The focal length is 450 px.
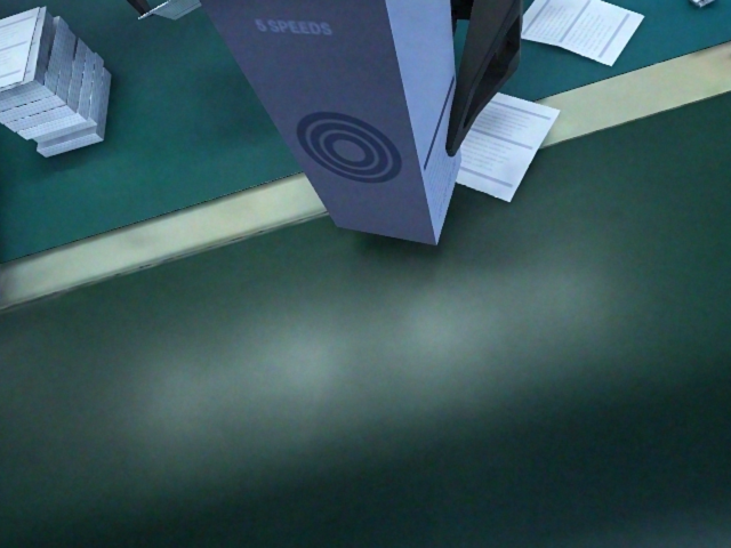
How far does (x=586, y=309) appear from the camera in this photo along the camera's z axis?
256mm

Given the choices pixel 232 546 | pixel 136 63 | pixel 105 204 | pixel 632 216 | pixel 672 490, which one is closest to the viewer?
pixel 672 490

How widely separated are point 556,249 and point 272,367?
19.5 centimetres

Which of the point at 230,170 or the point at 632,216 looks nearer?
the point at 632,216

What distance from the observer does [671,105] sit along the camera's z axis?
0.970ft

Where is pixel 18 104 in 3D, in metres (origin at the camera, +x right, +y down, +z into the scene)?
(-0.272, -0.133, 0.368)

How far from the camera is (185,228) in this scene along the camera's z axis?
0.348 meters

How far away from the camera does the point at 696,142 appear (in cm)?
28.3

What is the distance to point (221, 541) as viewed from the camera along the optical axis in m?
0.253

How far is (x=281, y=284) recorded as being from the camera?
311 millimetres

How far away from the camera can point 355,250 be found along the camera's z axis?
30.9cm

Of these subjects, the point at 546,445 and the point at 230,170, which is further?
the point at 230,170

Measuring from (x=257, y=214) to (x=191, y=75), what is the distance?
7.06 inches

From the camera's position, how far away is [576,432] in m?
0.232

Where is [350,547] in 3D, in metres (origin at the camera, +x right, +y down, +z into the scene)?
(-0.008, 0.144, 0.237)

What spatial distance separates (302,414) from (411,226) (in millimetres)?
130

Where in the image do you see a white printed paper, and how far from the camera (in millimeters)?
[6, 62], 350 millimeters

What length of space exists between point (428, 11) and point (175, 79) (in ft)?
1.105
